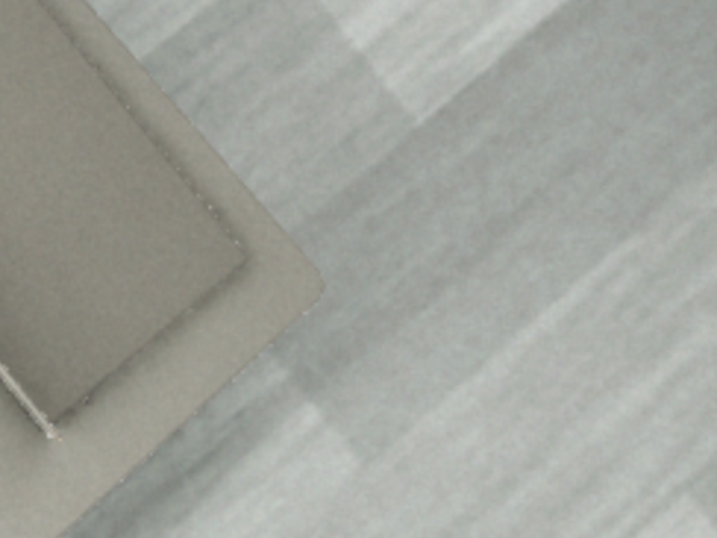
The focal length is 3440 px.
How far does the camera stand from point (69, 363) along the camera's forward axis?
2.89 meters

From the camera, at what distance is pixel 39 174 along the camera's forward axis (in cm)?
290.8

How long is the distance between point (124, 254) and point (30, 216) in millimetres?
87

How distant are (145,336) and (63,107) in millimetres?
208

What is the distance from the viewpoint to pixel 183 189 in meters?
2.95

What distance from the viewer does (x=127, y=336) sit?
9.539 ft

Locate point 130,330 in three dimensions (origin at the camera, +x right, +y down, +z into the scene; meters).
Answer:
(-0.192, 0.052, 2.909)

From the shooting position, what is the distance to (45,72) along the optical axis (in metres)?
2.93

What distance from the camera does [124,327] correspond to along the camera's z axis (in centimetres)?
290.8

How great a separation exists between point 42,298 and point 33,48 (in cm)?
21.6

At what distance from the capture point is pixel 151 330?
291.5 centimetres

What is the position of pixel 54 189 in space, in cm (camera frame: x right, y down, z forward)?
(-25.8, -6.7, 291.0)

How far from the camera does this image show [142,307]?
2.92 meters

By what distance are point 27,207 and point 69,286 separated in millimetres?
76

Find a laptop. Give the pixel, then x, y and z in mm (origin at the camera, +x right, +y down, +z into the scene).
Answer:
(36, 295), at (-270, 22, 2888)
